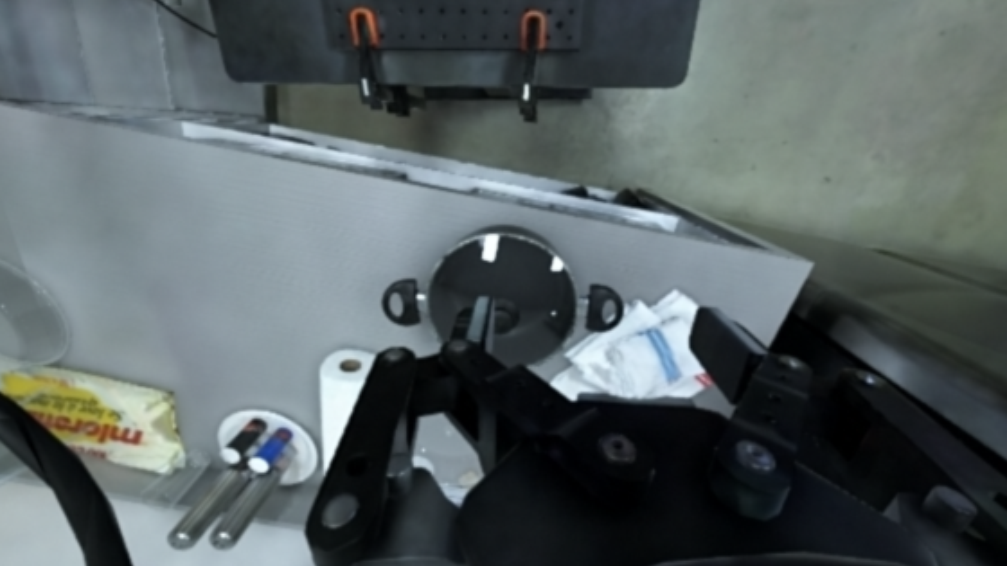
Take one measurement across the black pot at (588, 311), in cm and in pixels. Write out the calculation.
Real size ≈ 6.8 cm
Edges: (579, 308), (623, 308)
Size in the image = 623 - 579 = 44 px
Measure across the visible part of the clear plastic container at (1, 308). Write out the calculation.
Real size ≈ 22.6 cm
Edges: (1, 260), (1, 371)
Size in the image = 371 - 260 = 111 px
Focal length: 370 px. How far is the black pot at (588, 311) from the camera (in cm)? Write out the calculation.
Distance = focal length × real size / size in the image = 370 × 6.8 / 44 = 57.2 cm
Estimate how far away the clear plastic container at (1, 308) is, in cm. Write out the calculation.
Distance = focal length × real size / size in the image = 370 × 22.6 / 111 = 75.3 cm
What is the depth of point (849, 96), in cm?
132.9
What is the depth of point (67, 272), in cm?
71.5
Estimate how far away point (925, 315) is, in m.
0.62
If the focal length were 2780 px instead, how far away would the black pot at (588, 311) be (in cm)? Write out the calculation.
Distance = focal length × real size / size in the image = 2780 × 6.8 / 44 = 429.6 cm
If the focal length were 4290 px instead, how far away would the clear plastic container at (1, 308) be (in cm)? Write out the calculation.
Distance = focal length × real size / size in the image = 4290 × 22.6 / 111 = 873.5 cm
